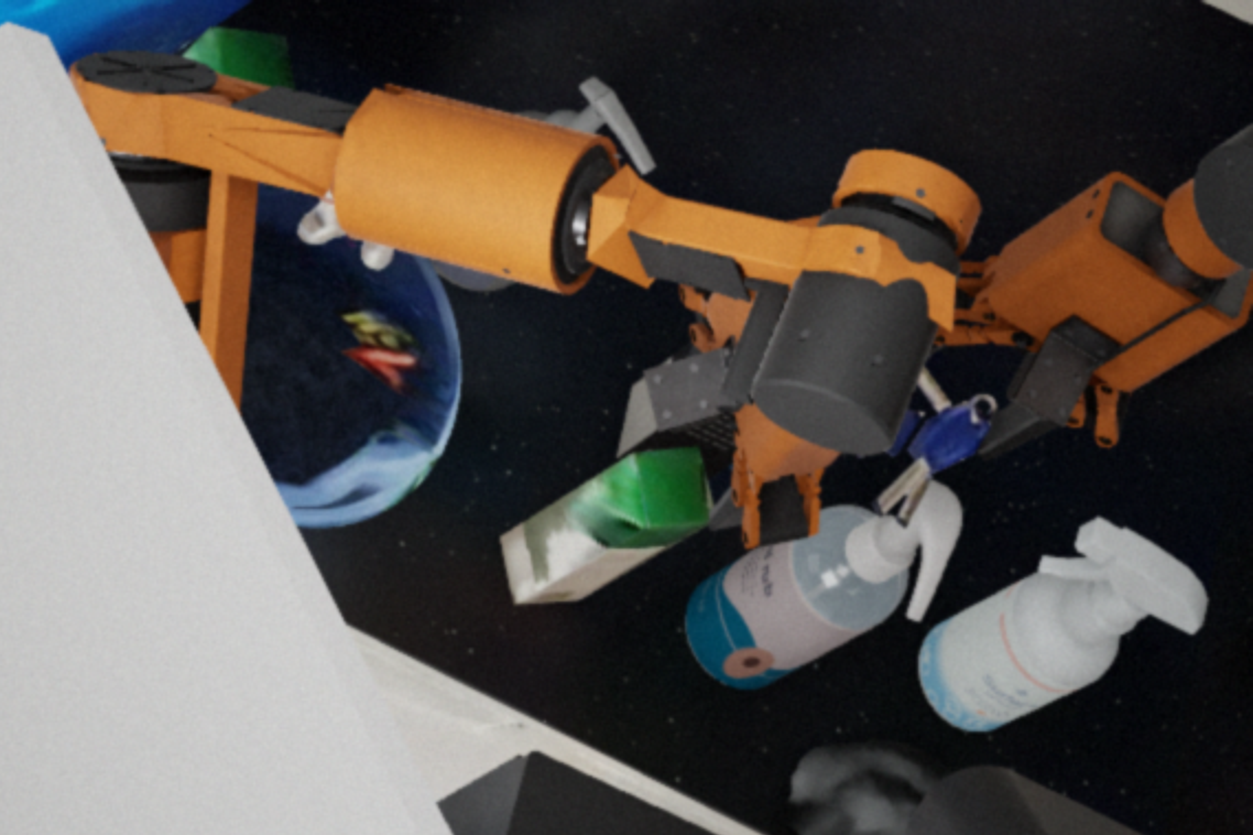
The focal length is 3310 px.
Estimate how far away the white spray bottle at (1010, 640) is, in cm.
176.5
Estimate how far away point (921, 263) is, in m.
1.154
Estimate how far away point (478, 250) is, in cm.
121.1
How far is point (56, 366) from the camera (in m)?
0.605
